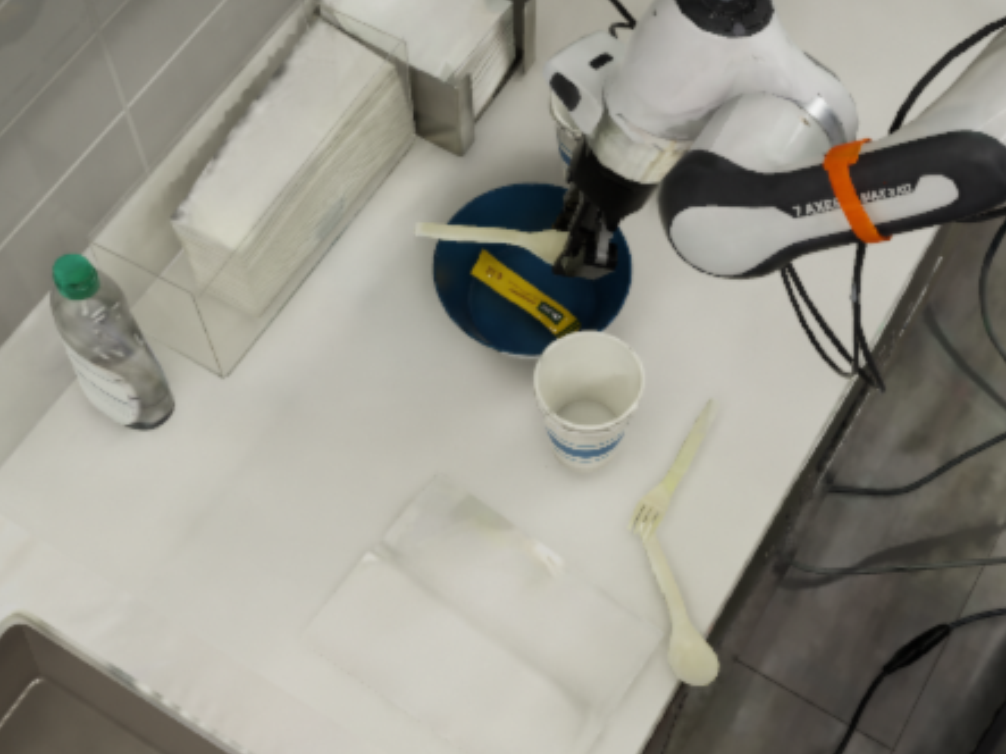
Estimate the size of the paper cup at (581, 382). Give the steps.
Actual span ~ 9.0 cm
Endpoints: (533, 382), (644, 382)
Span in the image = 644 - 533 = 111 px
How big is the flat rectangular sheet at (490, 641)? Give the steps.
Actual span ~ 24.3 cm
Endpoints: (365, 553), (605, 722)
Span in the image = sqrt((605 - 365)**2 + (722 - 553)**2) = 294 px
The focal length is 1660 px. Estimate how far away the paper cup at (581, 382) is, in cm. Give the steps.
Distance = focal length * actual span / span in the image = 1660 * 9.0 / 111 = 134.6 cm
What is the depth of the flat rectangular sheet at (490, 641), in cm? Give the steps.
Distance = focal length * actual span / span in the image = 1660 * 24.3 / 294 = 137.2 cm
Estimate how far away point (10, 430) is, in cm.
140.9
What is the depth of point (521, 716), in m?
1.33
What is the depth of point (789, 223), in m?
1.09
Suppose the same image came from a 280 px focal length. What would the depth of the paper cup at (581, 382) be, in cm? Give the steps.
Distance = focal length * actual span / span in the image = 280 * 9.0 / 111 = 22.7 cm
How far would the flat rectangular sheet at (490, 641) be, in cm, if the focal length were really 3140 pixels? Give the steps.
Distance = focal length * actual span / span in the image = 3140 * 24.3 / 294 = 259.5 cm
